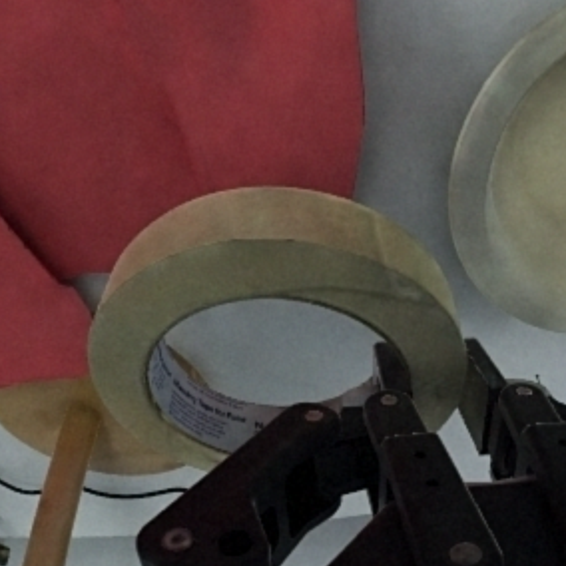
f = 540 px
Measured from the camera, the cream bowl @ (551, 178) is 20.9 centimeters away.
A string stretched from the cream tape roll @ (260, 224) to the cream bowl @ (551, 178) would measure 14.7 centimeters.
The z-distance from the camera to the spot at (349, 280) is 13.1 centimeters.
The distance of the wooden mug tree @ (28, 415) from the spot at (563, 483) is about 32.9 centimeters.
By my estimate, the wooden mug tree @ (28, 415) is 32.4 centimeters from the camera.
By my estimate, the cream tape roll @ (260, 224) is 12.8 centimeters from the camera.
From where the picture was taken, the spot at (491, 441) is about 13.3 centimeters away.
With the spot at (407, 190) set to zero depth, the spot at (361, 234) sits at -8.8 centimeters.
